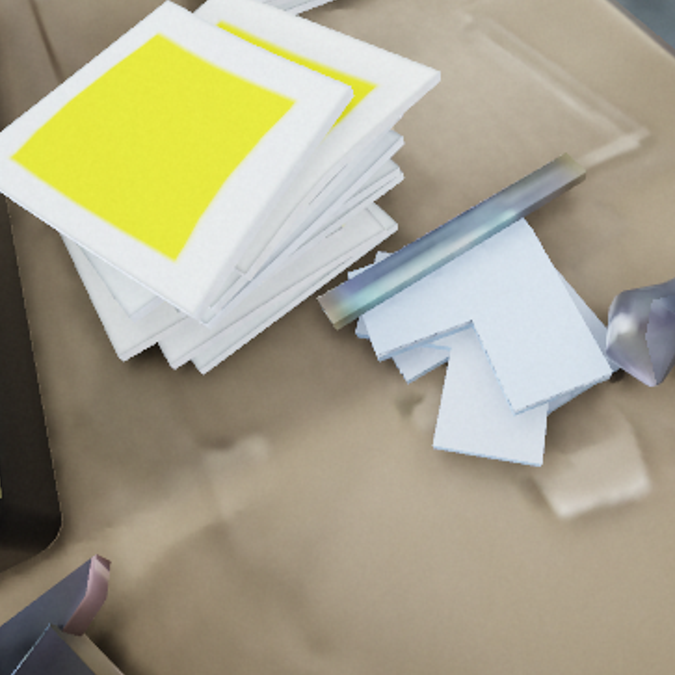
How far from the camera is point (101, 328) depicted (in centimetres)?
26.5

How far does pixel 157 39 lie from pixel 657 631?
0.898 ft

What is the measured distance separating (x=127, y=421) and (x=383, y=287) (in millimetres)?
112

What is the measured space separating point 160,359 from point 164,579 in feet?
0.27

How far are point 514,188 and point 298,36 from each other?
0.344 feet

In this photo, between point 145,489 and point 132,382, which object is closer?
point 145,489

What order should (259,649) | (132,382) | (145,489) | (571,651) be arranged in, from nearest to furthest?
(571,651) → (259,649) → (145,489) → (132,382)

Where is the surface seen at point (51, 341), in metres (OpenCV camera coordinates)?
(-0.116, 0.000, 0.267)

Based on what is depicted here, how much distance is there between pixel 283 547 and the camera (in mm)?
210

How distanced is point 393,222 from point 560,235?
0.07 m

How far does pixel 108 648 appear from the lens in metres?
0.21

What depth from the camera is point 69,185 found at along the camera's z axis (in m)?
0.21

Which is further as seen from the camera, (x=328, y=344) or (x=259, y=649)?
(x=328, y=344)

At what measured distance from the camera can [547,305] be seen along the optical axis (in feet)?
0.68

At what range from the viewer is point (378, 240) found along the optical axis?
252 millimetres

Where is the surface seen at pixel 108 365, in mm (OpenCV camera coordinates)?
(-90, 10, 256)

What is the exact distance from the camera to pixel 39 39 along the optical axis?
1.187ft

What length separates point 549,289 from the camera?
211mm

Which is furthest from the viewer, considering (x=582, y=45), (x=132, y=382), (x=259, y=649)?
(x=582, y=45)

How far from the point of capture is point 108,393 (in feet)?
0.82

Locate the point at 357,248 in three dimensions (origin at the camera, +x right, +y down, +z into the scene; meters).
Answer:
(0.010, -0.038, 0.244)

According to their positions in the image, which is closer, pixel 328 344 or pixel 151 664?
pixel 151 664

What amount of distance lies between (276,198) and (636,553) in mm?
165
